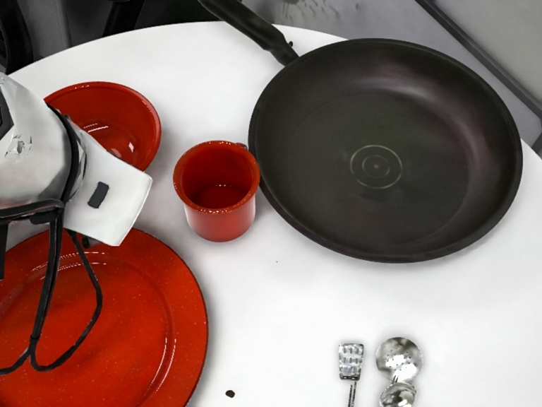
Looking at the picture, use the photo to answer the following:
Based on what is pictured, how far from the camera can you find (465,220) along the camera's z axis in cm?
71.8

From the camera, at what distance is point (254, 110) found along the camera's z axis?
2.428 feet

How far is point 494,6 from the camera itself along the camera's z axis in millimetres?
1014

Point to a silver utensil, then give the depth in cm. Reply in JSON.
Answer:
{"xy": [342, 345], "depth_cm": 64.8}

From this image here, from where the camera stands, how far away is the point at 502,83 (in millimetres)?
1063

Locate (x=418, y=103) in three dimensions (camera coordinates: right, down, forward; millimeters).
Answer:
(193, -130, 816)

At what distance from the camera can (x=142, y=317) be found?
65.4cm

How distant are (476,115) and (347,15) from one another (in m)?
0.66

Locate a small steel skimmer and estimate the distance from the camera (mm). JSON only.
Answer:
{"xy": [403, 376], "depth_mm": 637}

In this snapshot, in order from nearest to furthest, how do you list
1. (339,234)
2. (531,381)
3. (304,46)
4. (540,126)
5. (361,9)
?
(531,381) → (339,234) → (304,46) → (540,126) → (361,9)

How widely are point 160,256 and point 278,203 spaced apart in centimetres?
13.9

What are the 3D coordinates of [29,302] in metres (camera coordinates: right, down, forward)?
(-0.255, 0.104, 0.661)

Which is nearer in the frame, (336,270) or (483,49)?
(336,270)

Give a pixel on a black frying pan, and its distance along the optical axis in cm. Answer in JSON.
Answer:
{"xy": [406, 147], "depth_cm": 78.0}

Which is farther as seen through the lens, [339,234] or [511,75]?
[511,75]

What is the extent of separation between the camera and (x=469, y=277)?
0.70 m

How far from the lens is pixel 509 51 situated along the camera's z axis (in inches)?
40.62

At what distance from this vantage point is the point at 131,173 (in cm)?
49.0

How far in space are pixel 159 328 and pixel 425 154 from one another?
383 mm

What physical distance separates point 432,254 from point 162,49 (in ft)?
1.54

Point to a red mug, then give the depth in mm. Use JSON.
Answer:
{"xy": [209, 182], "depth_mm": 745}
